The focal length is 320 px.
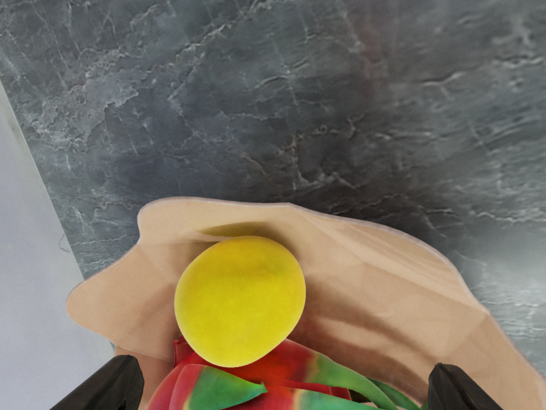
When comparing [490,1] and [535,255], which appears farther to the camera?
[535,255]

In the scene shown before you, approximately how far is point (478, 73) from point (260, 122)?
4.11 inches

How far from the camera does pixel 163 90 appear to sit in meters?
0.188

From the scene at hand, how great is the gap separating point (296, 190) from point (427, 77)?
85 mm

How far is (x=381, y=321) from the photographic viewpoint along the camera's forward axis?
0.177 m

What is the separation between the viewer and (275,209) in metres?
0.133

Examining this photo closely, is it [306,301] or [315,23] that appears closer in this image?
[315,23]

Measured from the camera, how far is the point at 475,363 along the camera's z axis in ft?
0.460

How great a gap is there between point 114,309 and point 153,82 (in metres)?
0.134

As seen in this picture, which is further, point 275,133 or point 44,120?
point 44,120

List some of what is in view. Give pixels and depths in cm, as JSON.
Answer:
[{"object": "yellow fruit", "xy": [241, 323], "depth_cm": 13.0}]

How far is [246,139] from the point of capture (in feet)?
0.597

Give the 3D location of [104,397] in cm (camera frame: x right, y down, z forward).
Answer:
(-3.9, 4.5, 7.6)

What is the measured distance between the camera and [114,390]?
0.265 feet

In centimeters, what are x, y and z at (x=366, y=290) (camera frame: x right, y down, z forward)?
(5.1, 4.6, 17.0)

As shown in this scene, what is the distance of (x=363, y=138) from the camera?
159mm

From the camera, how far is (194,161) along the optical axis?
19.9 centimetres
